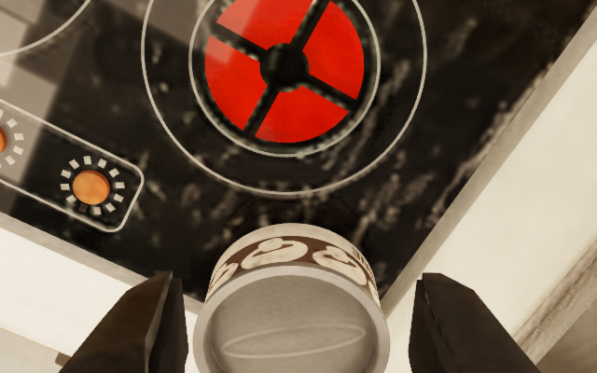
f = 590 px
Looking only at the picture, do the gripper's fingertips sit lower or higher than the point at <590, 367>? higher
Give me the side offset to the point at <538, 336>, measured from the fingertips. right: 9.4 cm
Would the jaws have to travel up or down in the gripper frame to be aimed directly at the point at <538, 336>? down
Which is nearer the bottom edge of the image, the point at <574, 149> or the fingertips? the fingertips
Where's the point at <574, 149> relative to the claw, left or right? right
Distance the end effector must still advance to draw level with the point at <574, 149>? 7.8 cm
